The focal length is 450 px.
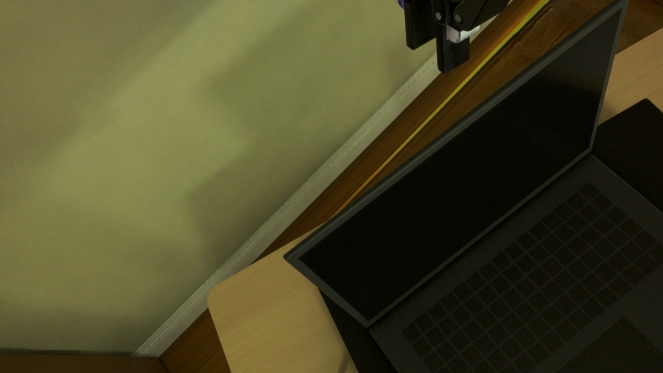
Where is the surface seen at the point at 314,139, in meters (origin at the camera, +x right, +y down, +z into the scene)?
(-0.053, -0.154, 1.461)

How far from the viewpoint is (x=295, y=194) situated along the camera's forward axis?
62.76 inches

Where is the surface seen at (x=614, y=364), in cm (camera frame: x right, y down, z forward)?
(28.5, 18.0, 45.4)

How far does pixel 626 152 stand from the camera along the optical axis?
542 mm

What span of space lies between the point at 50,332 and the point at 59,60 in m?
0.767

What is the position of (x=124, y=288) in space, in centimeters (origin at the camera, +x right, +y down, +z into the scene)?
(-57.7, 28.2, 126.3)

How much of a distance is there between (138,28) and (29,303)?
69.8cm

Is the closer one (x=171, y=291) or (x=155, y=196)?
(x=155, y=196)

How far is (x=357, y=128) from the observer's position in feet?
5.290

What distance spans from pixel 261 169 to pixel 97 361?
2.388 feet

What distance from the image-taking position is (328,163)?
5.297 feet

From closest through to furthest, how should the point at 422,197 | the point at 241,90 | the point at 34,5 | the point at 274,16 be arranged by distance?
the point at 422,197, the point at 34,5, the point at 274,16, the point at 241,90

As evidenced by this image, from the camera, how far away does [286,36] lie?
1.077 m

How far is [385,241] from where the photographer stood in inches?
15.82

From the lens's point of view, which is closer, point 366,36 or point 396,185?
point 396,185

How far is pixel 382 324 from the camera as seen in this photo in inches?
20.59

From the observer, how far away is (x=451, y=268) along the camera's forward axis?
0.527 m

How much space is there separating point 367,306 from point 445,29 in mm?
305

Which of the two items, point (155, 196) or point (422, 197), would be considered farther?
point (155, 196)

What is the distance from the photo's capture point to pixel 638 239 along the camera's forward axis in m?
0.490

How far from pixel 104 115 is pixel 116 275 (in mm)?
518

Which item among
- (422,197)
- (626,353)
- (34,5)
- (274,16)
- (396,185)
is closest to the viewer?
(396,185)

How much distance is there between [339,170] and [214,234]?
532mm
